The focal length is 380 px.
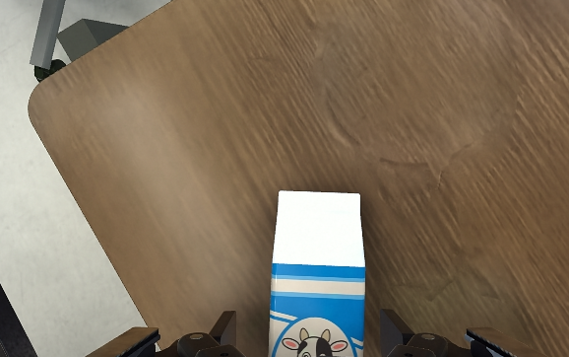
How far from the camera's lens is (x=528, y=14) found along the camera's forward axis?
195 mm

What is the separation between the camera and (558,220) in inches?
7.42

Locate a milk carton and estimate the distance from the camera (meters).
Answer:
(311, 290), 0.155 meters

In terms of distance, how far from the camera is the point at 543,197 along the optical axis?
18.9cm

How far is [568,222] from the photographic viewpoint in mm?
188

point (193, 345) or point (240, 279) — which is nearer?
point (193, 345)

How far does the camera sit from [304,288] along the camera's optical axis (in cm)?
15.5

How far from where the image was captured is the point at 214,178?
0.20 m

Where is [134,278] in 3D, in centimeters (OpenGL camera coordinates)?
(-7.8, -5.2, -19.9)

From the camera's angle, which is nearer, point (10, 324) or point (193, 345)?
point (193, 345)

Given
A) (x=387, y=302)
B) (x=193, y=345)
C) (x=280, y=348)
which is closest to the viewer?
(x=193, y=345)

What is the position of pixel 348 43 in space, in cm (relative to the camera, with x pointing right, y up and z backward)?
(3.5, 7.2, -19.9)

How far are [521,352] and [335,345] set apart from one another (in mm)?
68

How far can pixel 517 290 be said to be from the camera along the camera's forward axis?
0.19 metres

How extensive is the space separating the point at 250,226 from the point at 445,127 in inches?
4.49

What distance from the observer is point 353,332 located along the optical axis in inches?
6.03

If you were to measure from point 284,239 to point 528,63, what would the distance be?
6.20 inches

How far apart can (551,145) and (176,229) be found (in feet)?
0.66
